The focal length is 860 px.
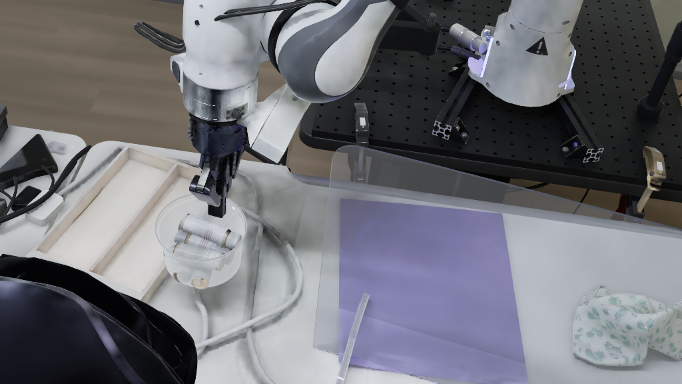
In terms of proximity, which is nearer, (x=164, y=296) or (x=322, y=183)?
(x=164, y=296)

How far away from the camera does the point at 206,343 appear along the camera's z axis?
1134mm

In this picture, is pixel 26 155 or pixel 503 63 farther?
pixel 503 63

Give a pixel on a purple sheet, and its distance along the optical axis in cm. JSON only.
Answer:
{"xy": [357, 362], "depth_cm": 115.0}

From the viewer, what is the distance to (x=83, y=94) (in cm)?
260.8

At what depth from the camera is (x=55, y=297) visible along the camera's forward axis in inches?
24.70

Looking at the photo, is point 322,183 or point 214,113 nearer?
point 214,113

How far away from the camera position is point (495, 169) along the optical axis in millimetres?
1455

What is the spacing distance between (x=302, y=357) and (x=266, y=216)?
26.4 cm

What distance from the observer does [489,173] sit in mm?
1463

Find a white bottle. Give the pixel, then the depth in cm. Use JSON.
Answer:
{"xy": [193, 221], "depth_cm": 111.5}

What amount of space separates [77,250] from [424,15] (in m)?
0.843

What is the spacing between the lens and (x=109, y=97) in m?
2.609

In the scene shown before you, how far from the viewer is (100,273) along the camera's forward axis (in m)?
1.220

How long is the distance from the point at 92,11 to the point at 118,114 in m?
0.556

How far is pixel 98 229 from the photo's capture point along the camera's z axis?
127.9cm

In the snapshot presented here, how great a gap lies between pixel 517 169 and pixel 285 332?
0.513 metres

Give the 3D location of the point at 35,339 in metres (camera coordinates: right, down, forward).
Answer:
(-0.217, 0.105, 0.613)

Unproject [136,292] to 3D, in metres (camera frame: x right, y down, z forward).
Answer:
(-0.278, 0.136, 1.171)
